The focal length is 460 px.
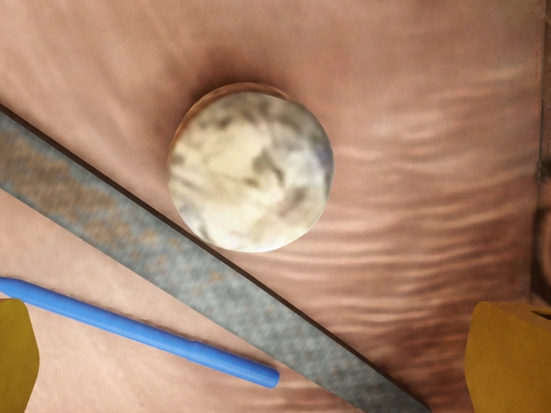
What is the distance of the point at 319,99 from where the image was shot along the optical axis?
0.576ft

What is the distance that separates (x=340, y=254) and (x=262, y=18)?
9.8 centimetres

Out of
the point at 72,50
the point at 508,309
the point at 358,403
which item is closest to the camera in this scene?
the point at 508,309

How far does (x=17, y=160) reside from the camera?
16.6 cm

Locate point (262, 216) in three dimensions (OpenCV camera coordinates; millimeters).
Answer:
(-4, 3, 151)

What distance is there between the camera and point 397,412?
8.84 inches

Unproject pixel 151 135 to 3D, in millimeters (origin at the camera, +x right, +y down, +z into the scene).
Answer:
(-46, -26, 174)

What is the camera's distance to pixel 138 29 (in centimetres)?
16.2

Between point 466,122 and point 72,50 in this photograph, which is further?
point 466,122

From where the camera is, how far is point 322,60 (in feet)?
0.56

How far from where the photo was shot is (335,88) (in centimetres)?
17.5

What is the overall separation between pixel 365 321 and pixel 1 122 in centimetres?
16.7

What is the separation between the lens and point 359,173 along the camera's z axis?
0.614 ft

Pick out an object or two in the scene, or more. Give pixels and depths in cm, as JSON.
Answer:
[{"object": "blue pen", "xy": [82, 308], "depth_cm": 19.0}, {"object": "small short cylinder", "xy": [236, 177], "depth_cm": 14.4}]

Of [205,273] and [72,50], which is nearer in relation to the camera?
[72,50]

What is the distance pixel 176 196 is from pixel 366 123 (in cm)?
7.9

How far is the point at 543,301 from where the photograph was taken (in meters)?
0.21

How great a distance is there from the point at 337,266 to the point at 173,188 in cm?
8.4
